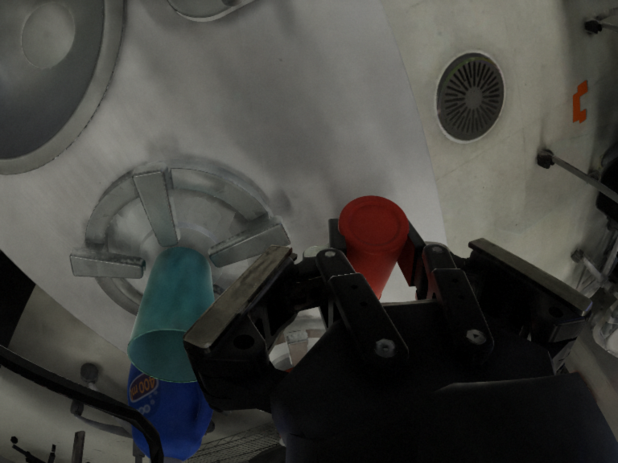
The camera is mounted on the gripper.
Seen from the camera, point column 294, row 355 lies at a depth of 25.2 cm.
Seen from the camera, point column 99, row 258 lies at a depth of 15.8 cm.
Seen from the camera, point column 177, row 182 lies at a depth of 16.0 cm.
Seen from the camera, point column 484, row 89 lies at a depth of 65.6 cm.
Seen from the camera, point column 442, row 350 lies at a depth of 7.8 cm.
